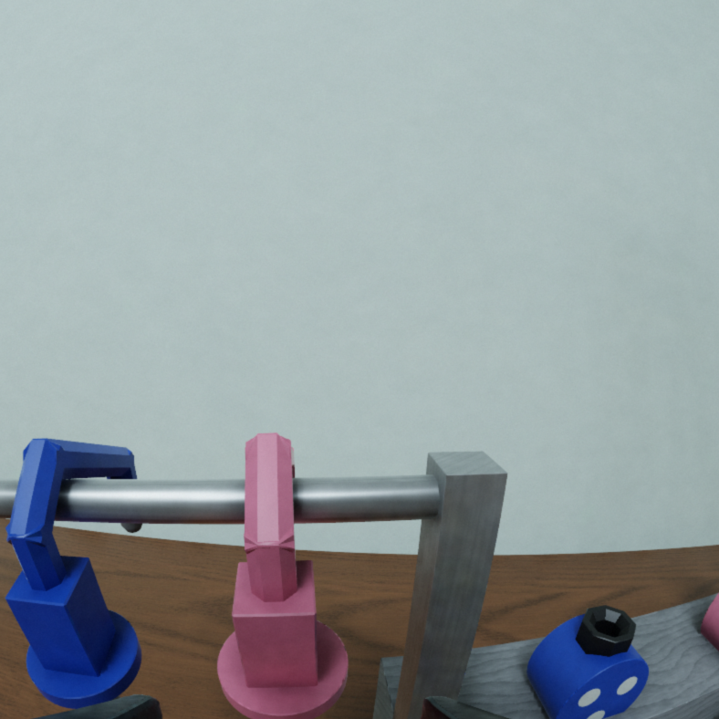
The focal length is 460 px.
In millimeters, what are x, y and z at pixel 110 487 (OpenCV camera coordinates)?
(-52, 26, 84)

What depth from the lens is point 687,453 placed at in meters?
0.38

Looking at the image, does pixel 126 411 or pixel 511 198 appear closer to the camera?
pixel 511 198

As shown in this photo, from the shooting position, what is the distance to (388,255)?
1.198 ft

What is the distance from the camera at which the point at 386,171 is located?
1.169 feet

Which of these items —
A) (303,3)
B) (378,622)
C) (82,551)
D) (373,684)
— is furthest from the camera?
(82,551)

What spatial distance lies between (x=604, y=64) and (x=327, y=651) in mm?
493

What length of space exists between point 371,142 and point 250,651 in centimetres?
36.5

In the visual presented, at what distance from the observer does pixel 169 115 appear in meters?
0.35

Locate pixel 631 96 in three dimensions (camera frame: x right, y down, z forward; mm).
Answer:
(258, -259, 340)

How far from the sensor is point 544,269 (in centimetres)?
36.5

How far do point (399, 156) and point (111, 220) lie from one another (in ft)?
0.83

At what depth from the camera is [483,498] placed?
91 mm

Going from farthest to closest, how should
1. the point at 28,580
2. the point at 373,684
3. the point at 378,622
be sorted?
the point at 378,622 > the point at 373,684 > the point at 28,580

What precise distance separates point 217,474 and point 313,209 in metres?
0.24

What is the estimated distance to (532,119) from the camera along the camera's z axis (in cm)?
34.7

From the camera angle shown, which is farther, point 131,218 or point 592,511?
point 592,511

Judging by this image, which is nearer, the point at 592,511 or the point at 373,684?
the point at 373,684

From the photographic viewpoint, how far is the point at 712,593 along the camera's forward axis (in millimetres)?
307

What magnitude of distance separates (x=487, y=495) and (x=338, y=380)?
11.48 inches

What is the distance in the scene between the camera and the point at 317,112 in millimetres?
349

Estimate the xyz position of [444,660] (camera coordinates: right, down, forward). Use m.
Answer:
(0.024, 0.073, 0.096)

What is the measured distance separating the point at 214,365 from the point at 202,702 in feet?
0.86
